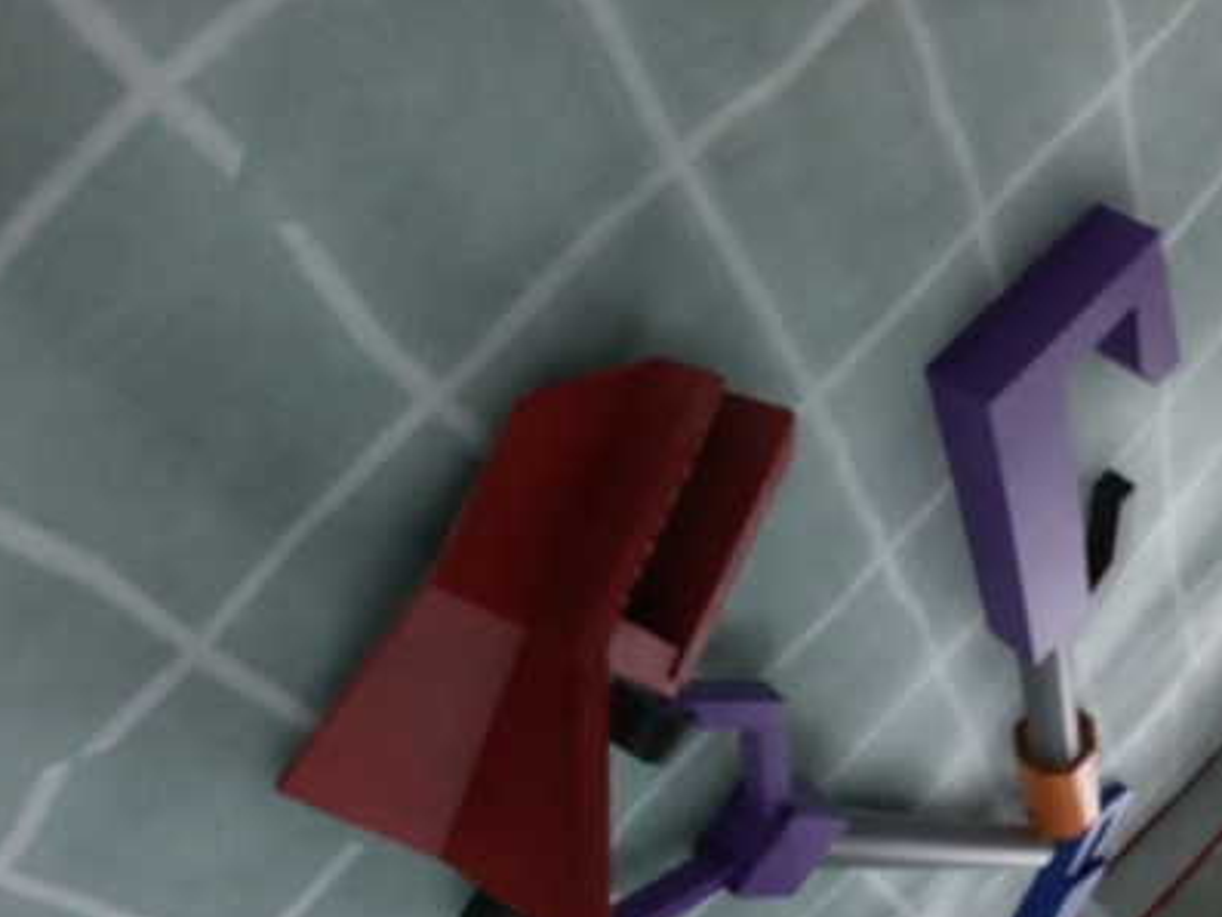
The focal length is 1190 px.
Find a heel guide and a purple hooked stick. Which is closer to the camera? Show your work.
Heel guide: at (635, 552), depth ≈ 12.0 cm
Purple hooked stick: at (995, 463), depth ≈ 18.1 cm
Depths: 12.0 < 18.1
Closer to the camera: heel guide
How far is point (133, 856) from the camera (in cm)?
14.1
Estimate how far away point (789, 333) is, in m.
0.156
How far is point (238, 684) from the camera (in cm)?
13.6
